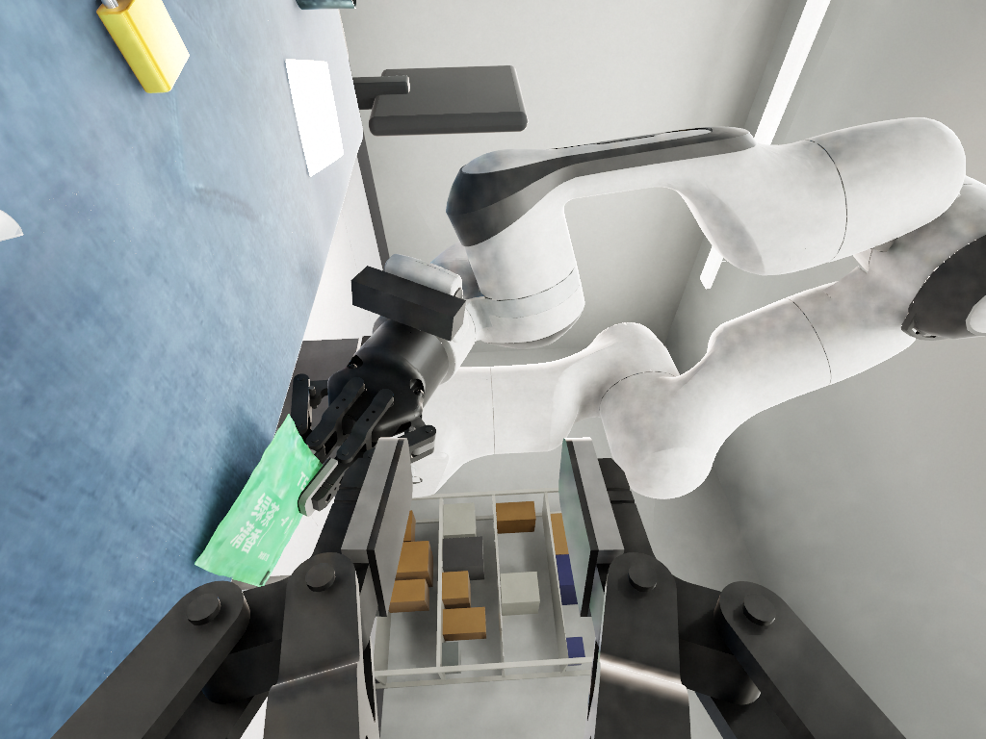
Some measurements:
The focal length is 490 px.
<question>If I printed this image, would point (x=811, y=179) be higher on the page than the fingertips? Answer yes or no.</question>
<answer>yes</answer>
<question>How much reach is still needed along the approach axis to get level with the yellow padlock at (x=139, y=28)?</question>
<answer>approx. 15.2 cm</answer>
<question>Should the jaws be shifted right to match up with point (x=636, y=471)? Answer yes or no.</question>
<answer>yes</answer>
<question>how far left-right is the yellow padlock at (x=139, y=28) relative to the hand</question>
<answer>left by 14.5 cm</answer>
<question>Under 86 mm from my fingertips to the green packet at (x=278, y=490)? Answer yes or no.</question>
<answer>no</answer>
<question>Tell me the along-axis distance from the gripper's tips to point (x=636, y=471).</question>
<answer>approx. 30.1 cm</answer>
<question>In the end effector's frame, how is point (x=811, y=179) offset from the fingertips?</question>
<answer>right by 25.5 cm, up by 1.9 cm, forward by 31.4 cm</answer>
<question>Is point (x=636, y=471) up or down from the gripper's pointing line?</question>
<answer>down</answer>
